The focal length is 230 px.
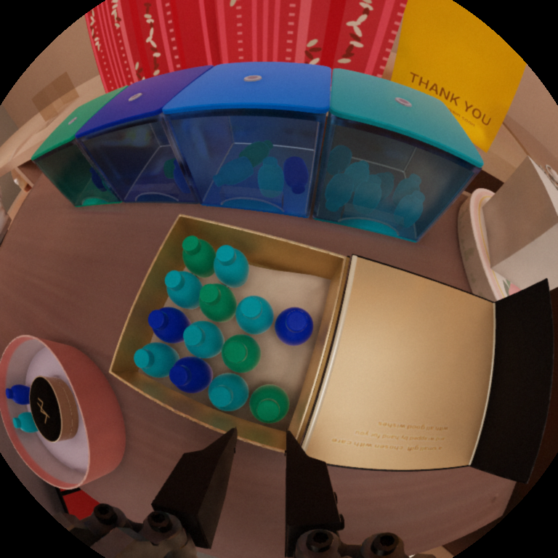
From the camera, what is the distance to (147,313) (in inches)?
5.85

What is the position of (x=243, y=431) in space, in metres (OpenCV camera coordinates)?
(-0.022, 0.093, 0.115)

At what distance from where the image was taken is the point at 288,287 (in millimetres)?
184

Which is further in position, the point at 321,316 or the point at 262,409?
the point at 321,316

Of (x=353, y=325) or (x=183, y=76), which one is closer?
(x=353, y=325)

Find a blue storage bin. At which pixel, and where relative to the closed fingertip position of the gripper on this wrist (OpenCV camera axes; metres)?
[271, 151], offset (0.003, -0.166, 0.062)

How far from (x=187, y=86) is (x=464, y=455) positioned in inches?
14.10

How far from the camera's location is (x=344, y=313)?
0.125 metres

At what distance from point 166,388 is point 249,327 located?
8.3cm

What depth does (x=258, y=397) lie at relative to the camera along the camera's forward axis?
12.6 cm

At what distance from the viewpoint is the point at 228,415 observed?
0.138 metres

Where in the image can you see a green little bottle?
(221, 306)

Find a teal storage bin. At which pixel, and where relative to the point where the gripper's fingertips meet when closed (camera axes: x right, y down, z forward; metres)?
(401, 149), offset (0.091, -0.159, 0.032)

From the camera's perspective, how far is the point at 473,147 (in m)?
0.106

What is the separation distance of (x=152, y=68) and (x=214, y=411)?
1.298 feet

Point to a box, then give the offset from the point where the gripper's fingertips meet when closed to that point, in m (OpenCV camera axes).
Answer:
[490, 386], offset (0.162, 0.007, 0.011)

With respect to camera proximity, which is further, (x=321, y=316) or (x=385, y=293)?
(x=321, y=316)

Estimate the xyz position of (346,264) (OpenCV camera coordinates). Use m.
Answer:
(0.044, -0.009, 0.142)

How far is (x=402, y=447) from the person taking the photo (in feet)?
0.307

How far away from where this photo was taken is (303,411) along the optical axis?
11.2cm

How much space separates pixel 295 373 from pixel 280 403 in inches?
1.28
